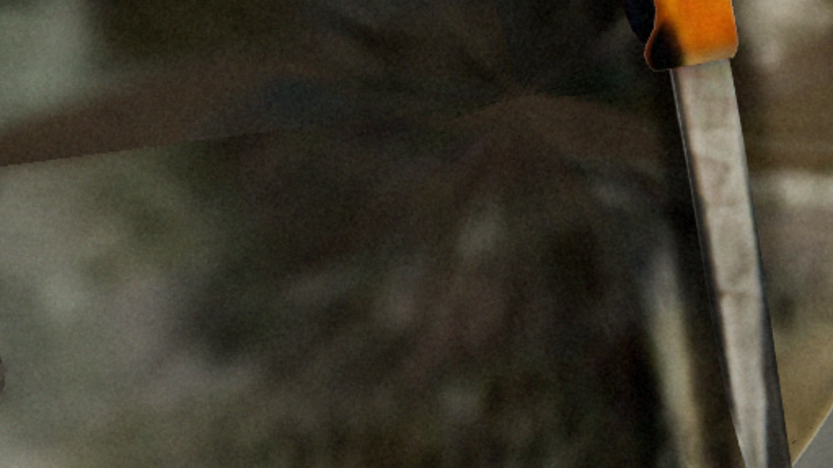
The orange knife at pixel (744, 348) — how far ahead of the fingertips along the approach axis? The approach-axis offset between the TCP and the orange knife is 8.4 cm.
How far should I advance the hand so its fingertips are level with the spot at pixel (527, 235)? The along-axis distance from the fingertips to the spot at pixel (527, 235) works out to 8.5 cm.
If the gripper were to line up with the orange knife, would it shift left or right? Measured against the claw, the orange knife lies right.
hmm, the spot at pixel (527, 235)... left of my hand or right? To center on the spot at pixel (527, 235), the arm must translate right.
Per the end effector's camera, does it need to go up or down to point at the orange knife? Judging by the wrist camera, the tool tip reaches alignment with the orange knife by moving down.
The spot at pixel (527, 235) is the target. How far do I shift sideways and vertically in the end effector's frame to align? In the tool frame, pointing the fingers straight at the spot at pixel (527, 235) calls for a shift of 1.2 cm to the right and 3.5 cm down.
